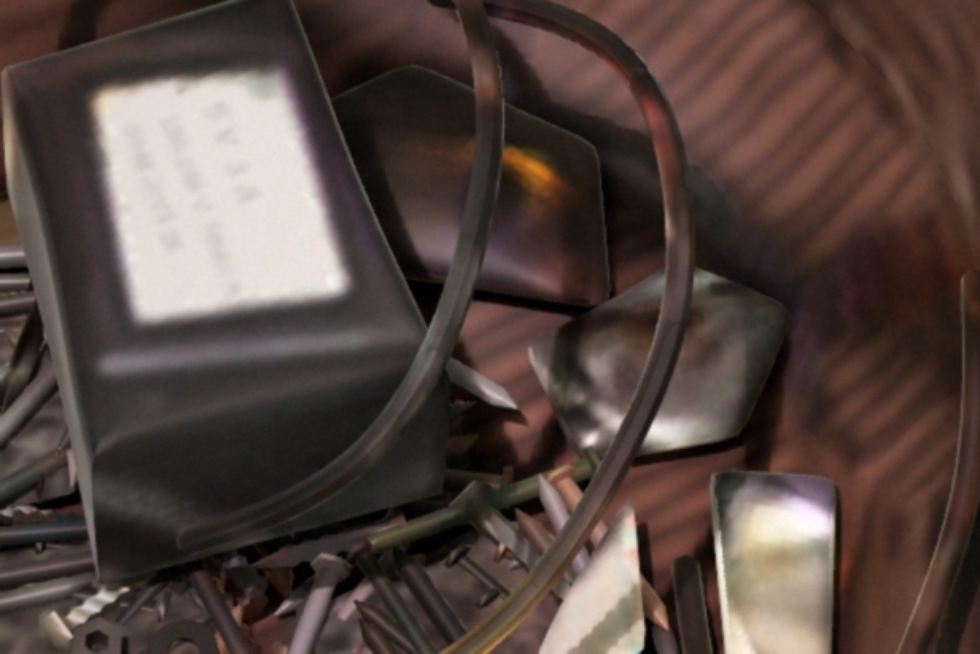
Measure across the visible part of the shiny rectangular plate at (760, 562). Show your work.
Physical size ≈ 1.4 cm
Edge pixels: (715, 562), (833, 562)
Apparent size = 833 − 715 = 118 px
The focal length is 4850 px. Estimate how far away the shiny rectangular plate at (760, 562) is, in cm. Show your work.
Distance from the camera = focal length × physical size ÷ apparent size = 4850 × 1.4 ÷ 118 = 57.5 cm
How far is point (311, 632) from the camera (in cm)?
56.2
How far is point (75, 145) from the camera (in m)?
0.563
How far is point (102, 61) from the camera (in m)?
0.570
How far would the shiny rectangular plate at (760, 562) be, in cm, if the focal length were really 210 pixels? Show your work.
Distance from the camera = focal length × physical size ÷ apparent size = 210 × 1.4 ÷ 118 = 2.5 cm
